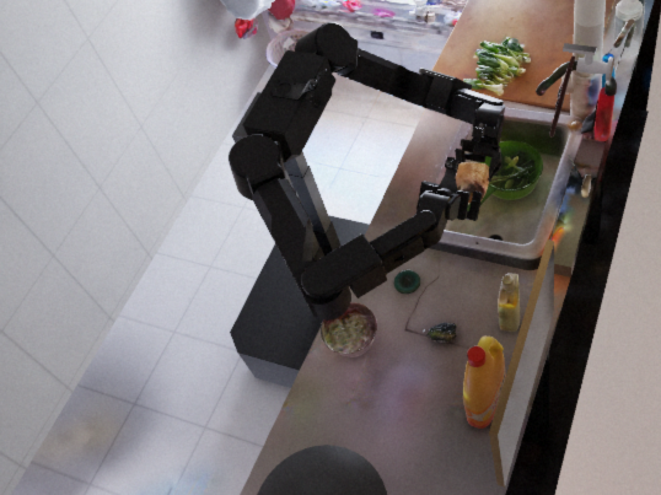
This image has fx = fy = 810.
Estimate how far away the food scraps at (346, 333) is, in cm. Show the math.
Actual size ≈ 12.4 cm
Edge pixels: (329, 345), (372, 317)
Apparent size = sqrt((372 - 329)^2 + (345 - 317)^2) = 51 px
Distance = focal length * actual size / apparent size = 810 * 12.4 / 51 = 196.9 cm
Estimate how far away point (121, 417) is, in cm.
291.2
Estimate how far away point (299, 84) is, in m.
1.950
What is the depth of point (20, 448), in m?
2.799
